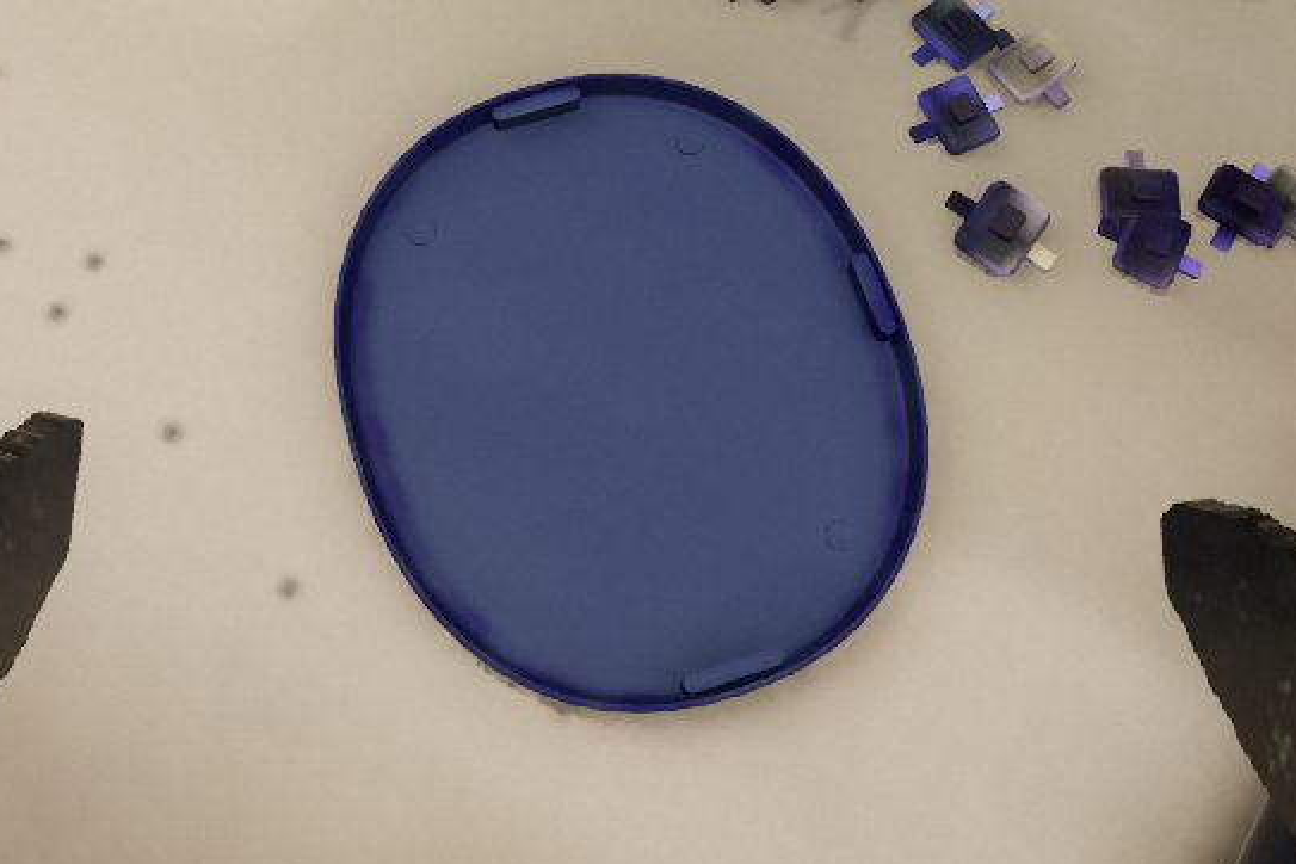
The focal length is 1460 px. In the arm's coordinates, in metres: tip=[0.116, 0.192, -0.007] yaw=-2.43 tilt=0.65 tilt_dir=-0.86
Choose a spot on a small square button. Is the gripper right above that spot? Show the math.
Small square button: at (1006, 208)
Spot straight below the gripper: (595, 545)
Error right in the image ≈ 0.051 m
Error up in the image ≈ 0.046 m
Image right, in the arm's axes = (cos(yaw), sin(yaw)) = (cos(-2.43), sin(-2.43)) = (-0.757, -0.653)
Image up, in the arm's axes = (-sin(yaw), cos(yaw)) = (0.653, -0.757)
Move = error right × image right + error up × image up = 0.051 × (-0.757, -0.653) + 0.046 × (0.653, -0.757) = (-0.009, -0.068) m
New position = tip + move = (0.116, 0.192) + (-0.009, -0.068) = (0.107, 0.124) m
Distance to move = √((-0.009)² + (-0.068)²) = 0.069 m
Lined up (within 0.02 m)? 0.069 ≥ 0.02, so no
